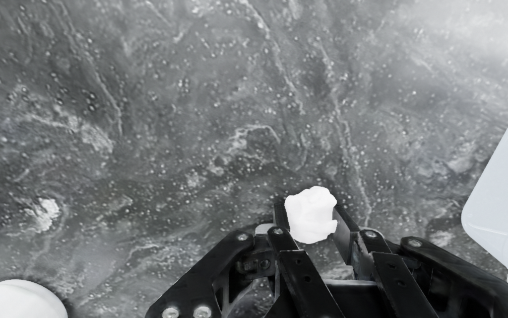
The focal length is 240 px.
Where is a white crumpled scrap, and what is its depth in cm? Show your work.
Location: (300, 212)
Edges: (307, 188), (318, 240)
Size in the image = sqrt((318 - 307)^2 + (240 - 188)^2) = 53 px
Real size ≈ 3.3 cm
Depth = focal length * real size / size in the image = 240 * 3.3 / 53 = 14.9 cm
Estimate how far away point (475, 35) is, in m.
0.13
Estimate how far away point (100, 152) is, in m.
0.16
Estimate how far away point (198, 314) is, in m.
0.07
